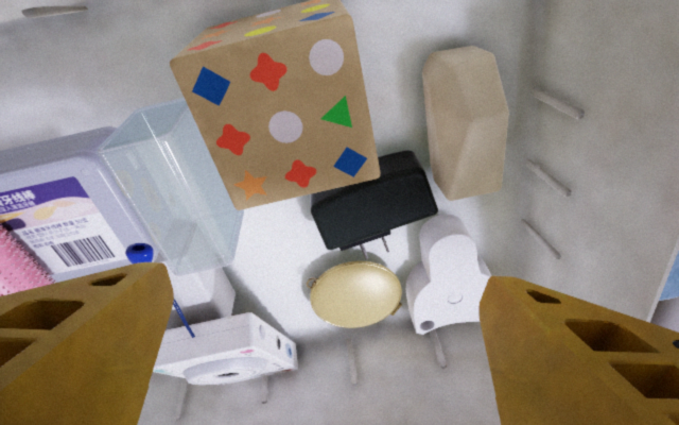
For the beige block at 464,99 and the black power adapter at 375,207, whose distance to the camera is larger?
Answer: the black power adapter
The brown patterned cube at 296,103 closer than 63 mm to the lens? (yes/no)
Answer: no
Work out how much farther pixel 539,33 lies from the camera than pixel 584,420 does.
Answer: 106 mm
Tell me which of pixel 501,287 and pixel 553,256 sits nearer to the lens.
Answer: pixel 501,287
Next: depth of pixel 525,53 minus depth of pixel 549,330.
Answer: 104 mm
What's the camera depth reading for the gold round compact mirror at 343,295?
Answer: 229 mm
What's the z-distance of pixel 323,374 from the camera?
Answer: 263 mm
